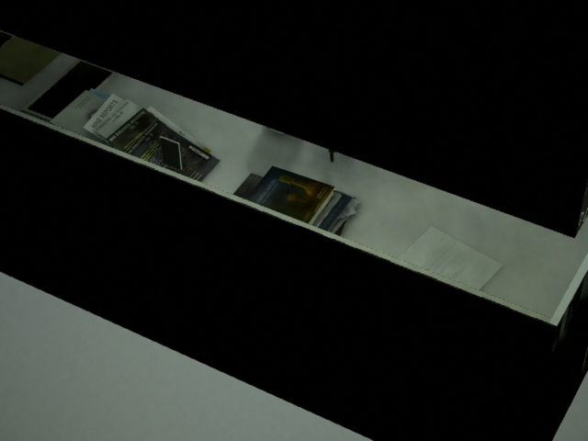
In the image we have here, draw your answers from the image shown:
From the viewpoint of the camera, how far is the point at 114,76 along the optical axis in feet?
15.440

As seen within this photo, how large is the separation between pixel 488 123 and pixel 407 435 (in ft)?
4.965

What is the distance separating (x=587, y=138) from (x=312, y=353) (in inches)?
61.41

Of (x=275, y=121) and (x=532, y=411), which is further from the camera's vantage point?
(x=532, y=411)

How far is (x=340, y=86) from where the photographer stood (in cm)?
348.2

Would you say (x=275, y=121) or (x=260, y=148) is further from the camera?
(x=260, y=148)

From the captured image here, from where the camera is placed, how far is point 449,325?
3.899 m

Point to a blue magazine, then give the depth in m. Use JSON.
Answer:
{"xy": [336, 212], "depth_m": 4.111}

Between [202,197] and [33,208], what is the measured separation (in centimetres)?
90.3

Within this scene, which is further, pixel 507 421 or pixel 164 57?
pixel 507 421

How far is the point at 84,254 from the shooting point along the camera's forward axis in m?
4.741

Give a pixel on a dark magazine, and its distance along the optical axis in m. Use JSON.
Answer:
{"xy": [146, 119], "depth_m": 4.387}

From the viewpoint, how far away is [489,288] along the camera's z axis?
3.906m

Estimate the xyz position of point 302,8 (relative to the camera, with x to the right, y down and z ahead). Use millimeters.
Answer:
(24, -576, 3368)

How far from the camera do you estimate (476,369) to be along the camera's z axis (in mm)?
3971

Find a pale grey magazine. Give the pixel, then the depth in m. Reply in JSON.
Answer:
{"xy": [96, 118], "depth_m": 4.366}

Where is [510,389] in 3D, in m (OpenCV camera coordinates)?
(0.690, 0.538, 3.945)

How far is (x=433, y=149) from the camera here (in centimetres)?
345.2

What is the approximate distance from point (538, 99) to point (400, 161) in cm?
52.7

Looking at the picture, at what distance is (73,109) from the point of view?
443.9cm
